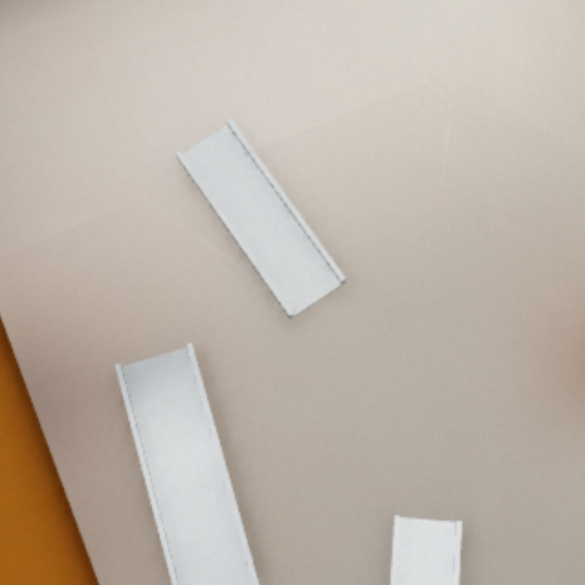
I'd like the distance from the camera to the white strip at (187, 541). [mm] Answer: 372
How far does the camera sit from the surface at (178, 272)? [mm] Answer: 390
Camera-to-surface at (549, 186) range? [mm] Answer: 394
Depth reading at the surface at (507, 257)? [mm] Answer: 389
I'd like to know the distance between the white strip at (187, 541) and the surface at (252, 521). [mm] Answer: 16
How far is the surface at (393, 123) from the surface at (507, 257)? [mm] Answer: 46
